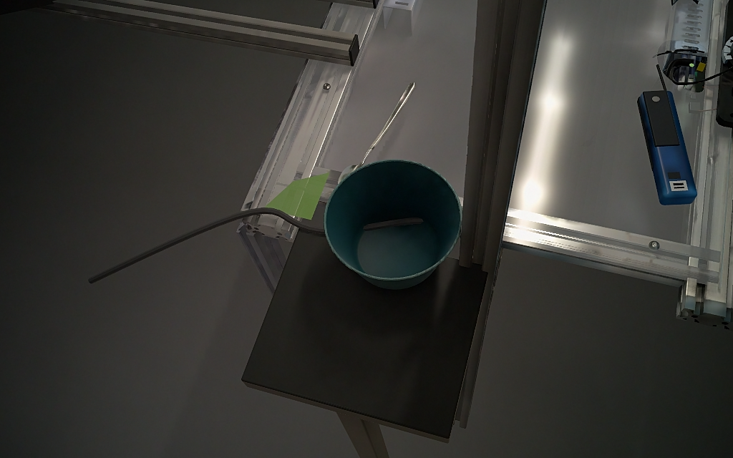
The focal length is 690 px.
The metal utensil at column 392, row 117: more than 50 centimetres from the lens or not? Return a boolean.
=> true
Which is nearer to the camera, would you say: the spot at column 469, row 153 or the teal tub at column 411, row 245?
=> Going with the spot at column 469, row 153.
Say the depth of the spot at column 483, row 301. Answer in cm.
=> 81.6 centimetres from the camera.
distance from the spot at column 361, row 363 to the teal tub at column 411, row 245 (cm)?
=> It's about 14.5 centimetres.
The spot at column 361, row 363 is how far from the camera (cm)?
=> About 70.7 centimetres from the camera.
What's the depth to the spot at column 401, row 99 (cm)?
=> I'd say 86.2 centimetres.
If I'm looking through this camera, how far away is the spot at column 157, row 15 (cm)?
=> Maybe 93.4 centimetres.
